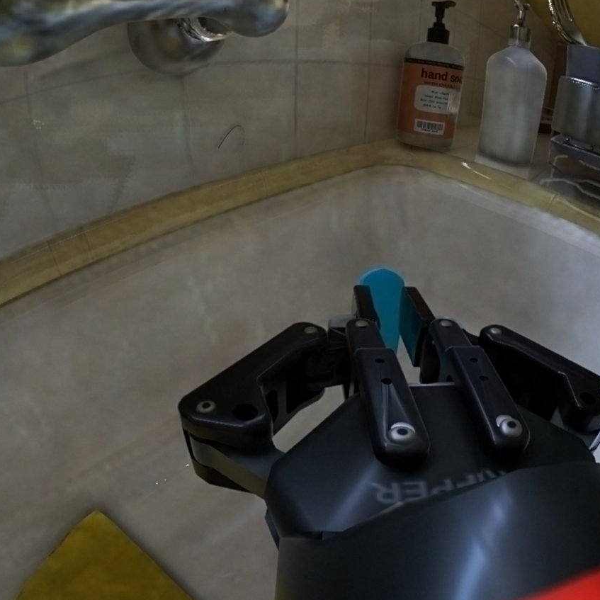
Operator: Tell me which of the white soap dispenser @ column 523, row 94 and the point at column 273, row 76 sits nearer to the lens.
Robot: point at column 273, row 76
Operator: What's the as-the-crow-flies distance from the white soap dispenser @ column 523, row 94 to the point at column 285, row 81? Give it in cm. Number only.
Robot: 26
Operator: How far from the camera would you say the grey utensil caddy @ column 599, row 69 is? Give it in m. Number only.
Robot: 0.22
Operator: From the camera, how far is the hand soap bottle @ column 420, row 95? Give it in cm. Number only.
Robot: 34
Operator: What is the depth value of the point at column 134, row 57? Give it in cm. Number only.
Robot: 18
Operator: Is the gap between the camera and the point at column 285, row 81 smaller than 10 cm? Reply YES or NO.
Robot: NO
